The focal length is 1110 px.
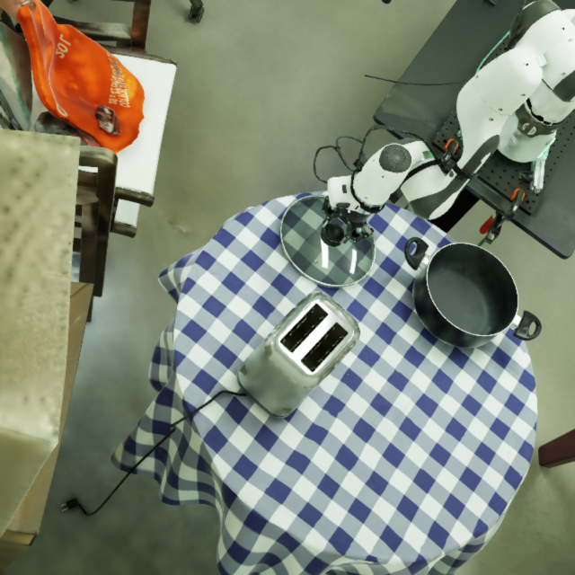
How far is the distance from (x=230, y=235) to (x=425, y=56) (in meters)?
0.76

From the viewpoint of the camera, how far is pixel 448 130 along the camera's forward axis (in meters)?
2.78

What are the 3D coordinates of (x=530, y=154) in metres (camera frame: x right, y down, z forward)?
(0.605, -0.330, 2.768)

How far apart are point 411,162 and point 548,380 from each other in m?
1.56

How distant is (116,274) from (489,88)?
143.8 centimetres

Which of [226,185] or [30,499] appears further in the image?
[226,185]

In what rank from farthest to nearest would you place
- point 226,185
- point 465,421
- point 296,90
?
point 296,90
point 226,185
point 465,421

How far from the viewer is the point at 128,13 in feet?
12.16

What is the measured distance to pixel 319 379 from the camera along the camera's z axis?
227.6 cm

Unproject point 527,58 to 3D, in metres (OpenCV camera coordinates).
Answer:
(0.472, -0.449, 2.181)

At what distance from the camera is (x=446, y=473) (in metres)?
2.50

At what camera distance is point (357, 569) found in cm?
243.3

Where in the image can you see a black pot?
(464,276)

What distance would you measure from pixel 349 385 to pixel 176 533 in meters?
0.79

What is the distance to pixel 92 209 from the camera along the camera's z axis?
2653 mm

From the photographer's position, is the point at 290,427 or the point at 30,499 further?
the point at 290,427

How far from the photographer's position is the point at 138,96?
2811 millimetres

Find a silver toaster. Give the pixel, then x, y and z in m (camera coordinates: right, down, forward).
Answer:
[280, 358], at (-0.014, 0.145, 2.264)

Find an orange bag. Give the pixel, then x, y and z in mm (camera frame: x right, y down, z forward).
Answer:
(110, 101), at (-444, -469, 2799)

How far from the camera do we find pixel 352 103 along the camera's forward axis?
388.4cm
